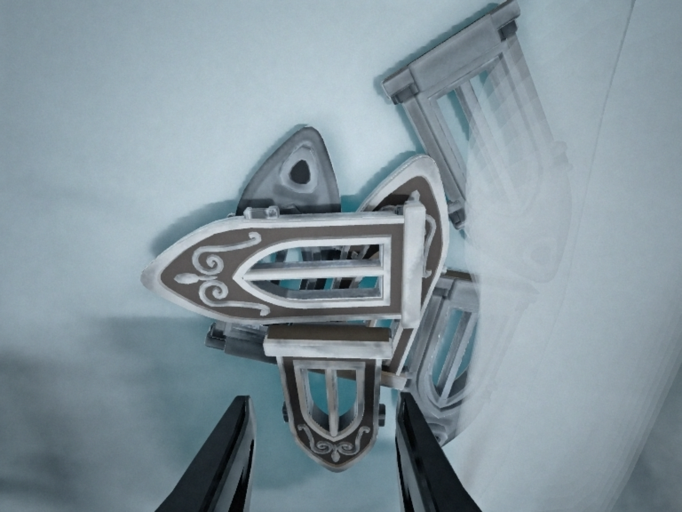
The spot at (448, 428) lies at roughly 14.0 centimetres from the camera.
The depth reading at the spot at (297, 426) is 13.0 centimetres.
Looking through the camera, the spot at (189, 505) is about 7.6 centimetres away.
